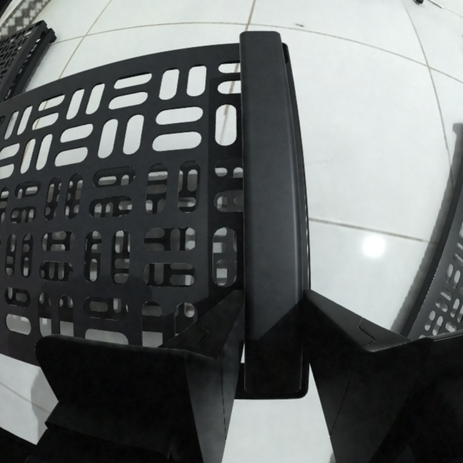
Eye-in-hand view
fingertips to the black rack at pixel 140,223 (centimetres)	6 to the left, then 2 up, then 4 forward
